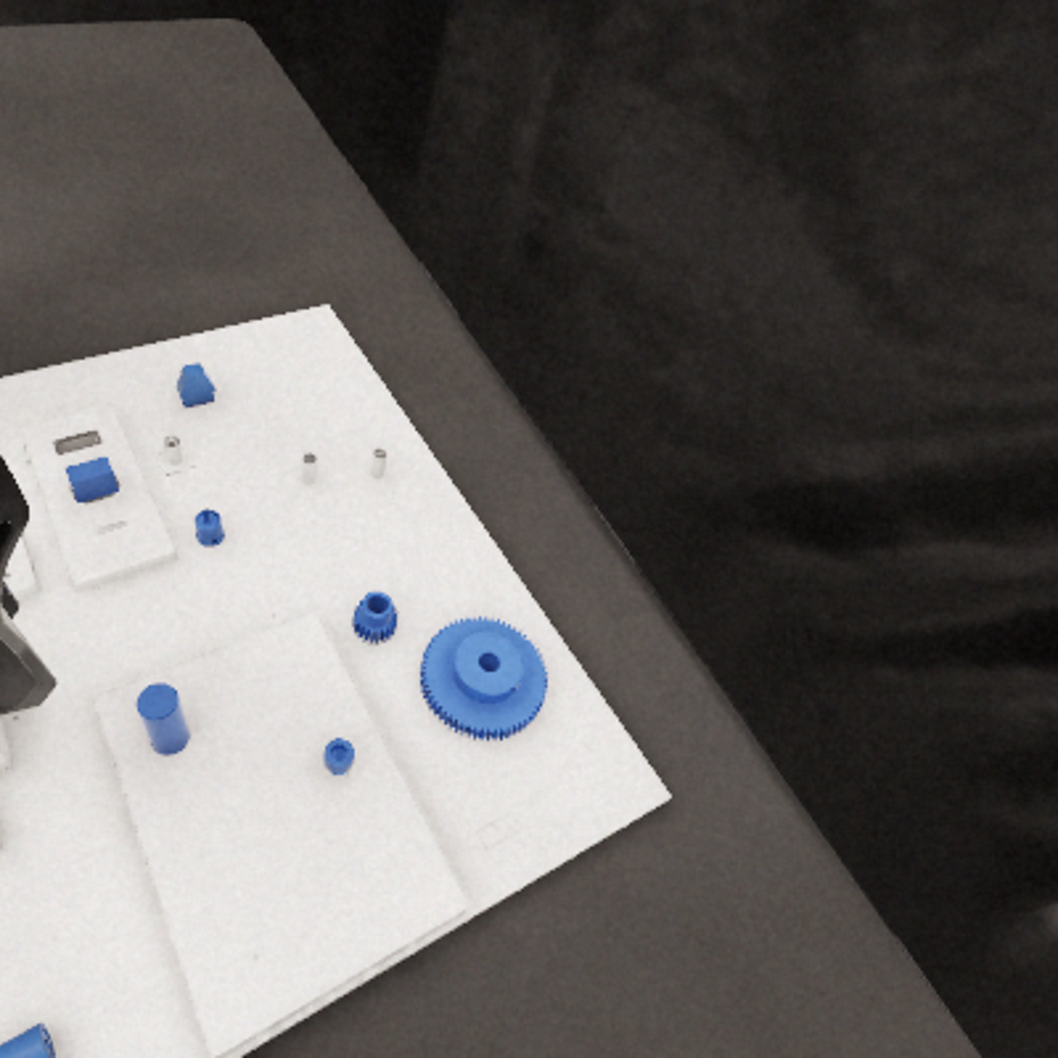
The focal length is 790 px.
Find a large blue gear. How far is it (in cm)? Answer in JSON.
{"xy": [495, 689], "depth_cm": 36.6}
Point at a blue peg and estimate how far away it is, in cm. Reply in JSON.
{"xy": [165, 702], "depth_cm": 31.0}
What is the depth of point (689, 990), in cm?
32.4
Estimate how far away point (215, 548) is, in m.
0.416
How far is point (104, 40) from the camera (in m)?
0.754
